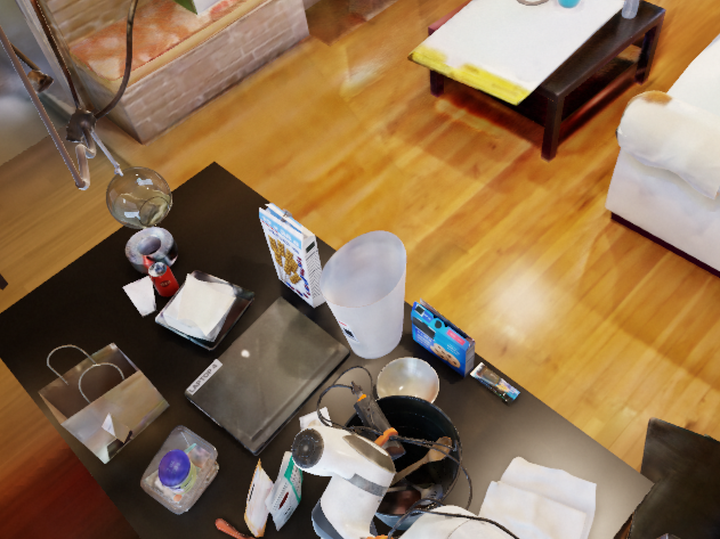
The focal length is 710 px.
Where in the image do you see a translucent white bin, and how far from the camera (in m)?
(365,319), 1.779 m

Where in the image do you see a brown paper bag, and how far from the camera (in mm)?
(113, 395), 1740 mm

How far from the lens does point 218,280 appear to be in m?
2.19

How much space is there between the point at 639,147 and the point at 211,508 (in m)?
1.99

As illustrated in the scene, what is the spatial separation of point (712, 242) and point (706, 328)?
1.113 ft

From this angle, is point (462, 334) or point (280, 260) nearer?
point (462, 334)

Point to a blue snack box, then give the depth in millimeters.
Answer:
(445,335), 1844 millimeters

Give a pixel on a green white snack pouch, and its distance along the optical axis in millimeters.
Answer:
[286, 488], 1644 millimeters

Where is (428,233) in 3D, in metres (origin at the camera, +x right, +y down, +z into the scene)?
(0.311, -0.166, 3.228)

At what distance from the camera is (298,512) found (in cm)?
175.6

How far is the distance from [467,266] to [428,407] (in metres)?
1.56

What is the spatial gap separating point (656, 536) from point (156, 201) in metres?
1.56

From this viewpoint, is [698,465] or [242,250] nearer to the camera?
[698,465]

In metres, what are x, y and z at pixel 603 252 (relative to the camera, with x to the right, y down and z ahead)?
(1.045, -0.073, 3.054)

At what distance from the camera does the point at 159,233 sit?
2.28 meters

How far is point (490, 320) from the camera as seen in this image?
2910mm

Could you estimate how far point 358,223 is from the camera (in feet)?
10.85

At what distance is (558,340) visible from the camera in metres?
2.82

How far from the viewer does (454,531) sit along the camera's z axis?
1020 millimetres

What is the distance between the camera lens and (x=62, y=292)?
2271 mm

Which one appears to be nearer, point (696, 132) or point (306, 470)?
point (306, 470)
